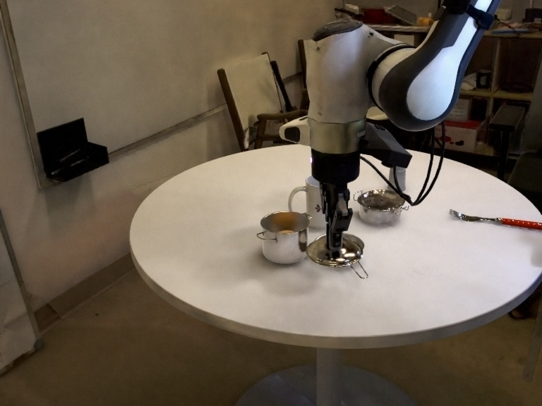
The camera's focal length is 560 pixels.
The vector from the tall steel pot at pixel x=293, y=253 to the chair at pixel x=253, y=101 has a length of 1.9 meters.
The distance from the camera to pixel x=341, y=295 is 1.0 meters.
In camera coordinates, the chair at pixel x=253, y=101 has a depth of 2.8 meters.
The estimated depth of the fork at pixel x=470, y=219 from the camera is 1.2 meters.
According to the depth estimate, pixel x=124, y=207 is 2.3 meters from the camera.
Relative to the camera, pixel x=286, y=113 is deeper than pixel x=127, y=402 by 0.7 meters.
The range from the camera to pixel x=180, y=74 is 2.4 meters.
